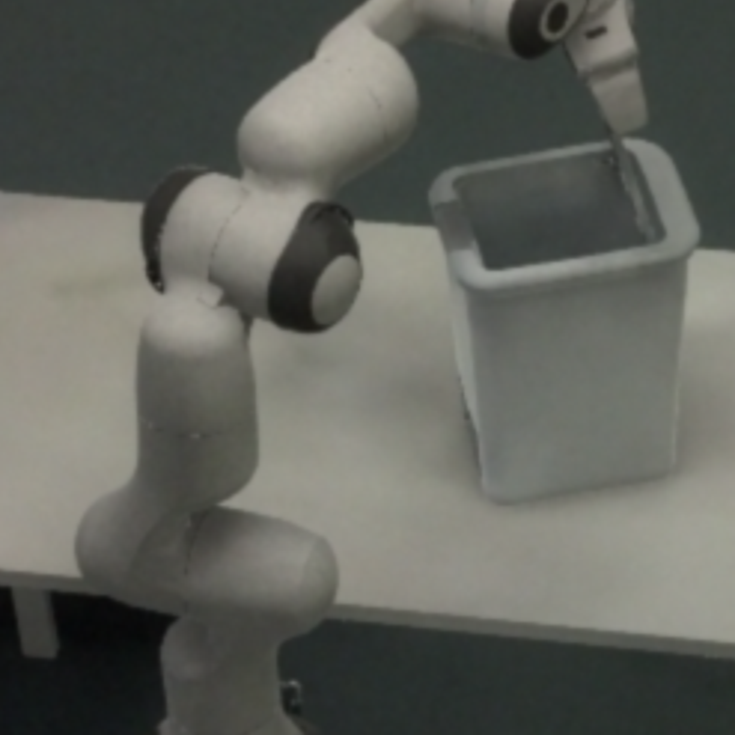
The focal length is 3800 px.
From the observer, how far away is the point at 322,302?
337.4 cm

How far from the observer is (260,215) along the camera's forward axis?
339.2 cm

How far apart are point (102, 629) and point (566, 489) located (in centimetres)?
106.8

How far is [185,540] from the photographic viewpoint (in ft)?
11.607

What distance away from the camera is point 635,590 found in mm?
3988

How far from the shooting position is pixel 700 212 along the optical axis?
5543mm

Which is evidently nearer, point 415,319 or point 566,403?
point 566,403

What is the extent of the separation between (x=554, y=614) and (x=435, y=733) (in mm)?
910

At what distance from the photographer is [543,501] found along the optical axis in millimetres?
4090

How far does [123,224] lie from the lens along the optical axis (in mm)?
4455

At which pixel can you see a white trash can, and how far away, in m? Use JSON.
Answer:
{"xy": [543, 278], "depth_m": 3.854}

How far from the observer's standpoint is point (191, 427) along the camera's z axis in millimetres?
3418

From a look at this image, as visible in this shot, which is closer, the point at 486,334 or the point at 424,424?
the point at 486,334

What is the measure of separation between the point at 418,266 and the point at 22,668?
3.067 ft

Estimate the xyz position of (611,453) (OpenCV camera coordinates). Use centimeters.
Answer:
(26.1, 9.2, 406.1)

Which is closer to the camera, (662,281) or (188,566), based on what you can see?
(188,566)

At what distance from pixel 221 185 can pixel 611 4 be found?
485mm

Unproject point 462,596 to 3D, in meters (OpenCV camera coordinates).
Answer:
(0.100, 0.241, 3.996)
